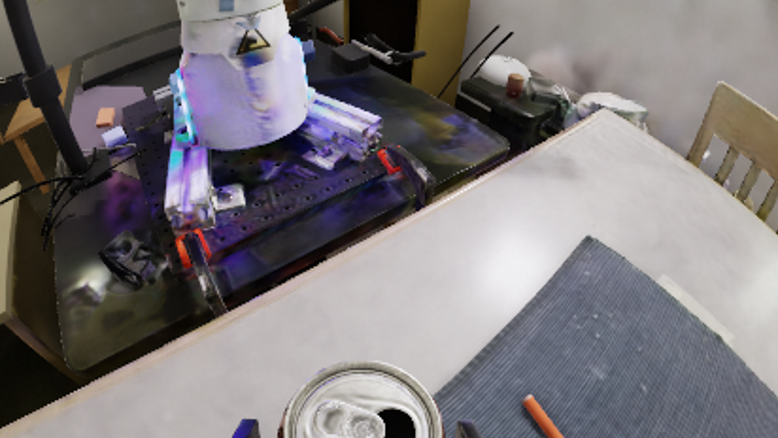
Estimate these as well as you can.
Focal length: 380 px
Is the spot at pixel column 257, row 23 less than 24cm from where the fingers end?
Nope.
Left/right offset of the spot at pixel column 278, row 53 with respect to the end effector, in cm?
Left by 8.3cm.
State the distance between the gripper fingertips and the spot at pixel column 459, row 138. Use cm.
43.1cm.
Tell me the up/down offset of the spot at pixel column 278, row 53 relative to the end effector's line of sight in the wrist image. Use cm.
Up by 26.3cm.
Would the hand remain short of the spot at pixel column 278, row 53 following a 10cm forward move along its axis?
Yep.
